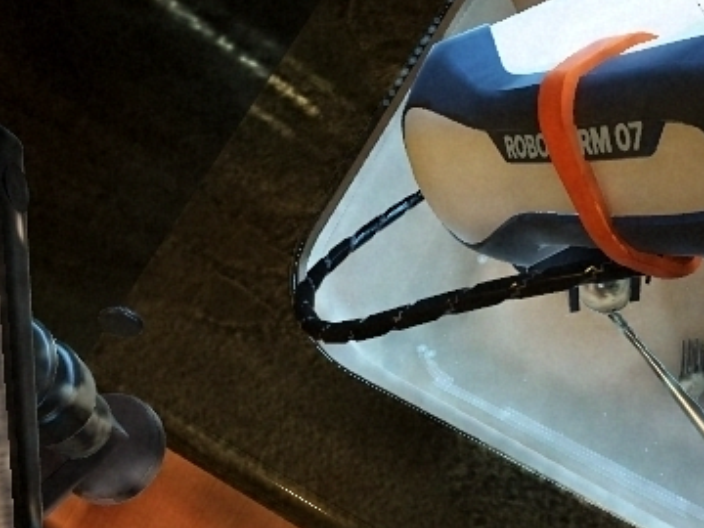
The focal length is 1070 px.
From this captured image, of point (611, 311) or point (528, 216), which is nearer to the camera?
point (528, 216)

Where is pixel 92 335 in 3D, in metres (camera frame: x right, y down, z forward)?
(-0.166, 0.046, 0.682)

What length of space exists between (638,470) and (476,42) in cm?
48.8

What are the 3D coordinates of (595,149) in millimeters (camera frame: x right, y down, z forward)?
(71, -33, 315)

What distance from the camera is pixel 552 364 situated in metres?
0.847

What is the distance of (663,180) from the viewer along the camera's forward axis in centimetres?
29.4

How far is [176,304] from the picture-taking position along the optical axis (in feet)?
2.229

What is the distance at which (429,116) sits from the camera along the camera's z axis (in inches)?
16.48

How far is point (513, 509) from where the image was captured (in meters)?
0.594

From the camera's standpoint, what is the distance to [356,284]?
0.757m

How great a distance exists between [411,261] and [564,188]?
479 millimetres

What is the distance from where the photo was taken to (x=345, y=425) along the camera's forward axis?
2.066ft

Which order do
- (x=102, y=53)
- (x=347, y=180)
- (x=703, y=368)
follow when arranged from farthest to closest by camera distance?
(x=703, y=368) → (x=102, y=53) → (x=347, y=180)

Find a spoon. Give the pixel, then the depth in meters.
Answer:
[601,296], 0.711 meters

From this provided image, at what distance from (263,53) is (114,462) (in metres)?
0.376

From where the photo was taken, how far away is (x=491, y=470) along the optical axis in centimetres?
60.5

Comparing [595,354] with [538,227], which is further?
[595,354]

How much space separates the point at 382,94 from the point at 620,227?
40.5 cm
